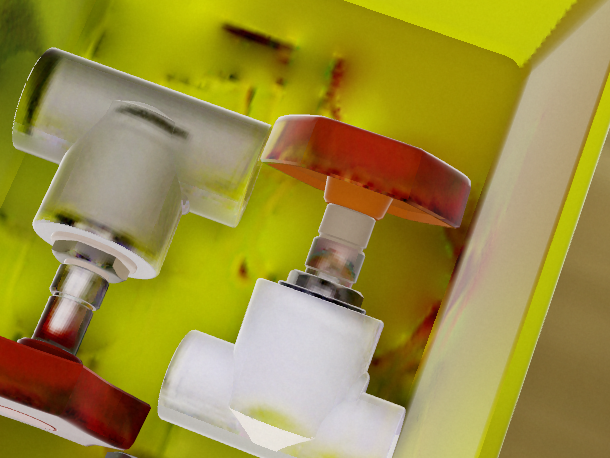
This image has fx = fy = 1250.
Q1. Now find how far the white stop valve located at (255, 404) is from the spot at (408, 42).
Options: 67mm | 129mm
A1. 129mm

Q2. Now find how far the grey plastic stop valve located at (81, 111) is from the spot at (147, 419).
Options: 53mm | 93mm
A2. 93mm

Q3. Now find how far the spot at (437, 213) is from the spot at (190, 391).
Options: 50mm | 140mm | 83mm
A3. 83mm

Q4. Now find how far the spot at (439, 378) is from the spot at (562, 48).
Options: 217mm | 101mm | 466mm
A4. 101mm

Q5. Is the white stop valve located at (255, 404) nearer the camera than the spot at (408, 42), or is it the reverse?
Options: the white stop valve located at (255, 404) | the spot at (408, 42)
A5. the white stop valve located at (255, 404)

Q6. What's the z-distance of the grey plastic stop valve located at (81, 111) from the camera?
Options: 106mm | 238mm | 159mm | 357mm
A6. 357mm

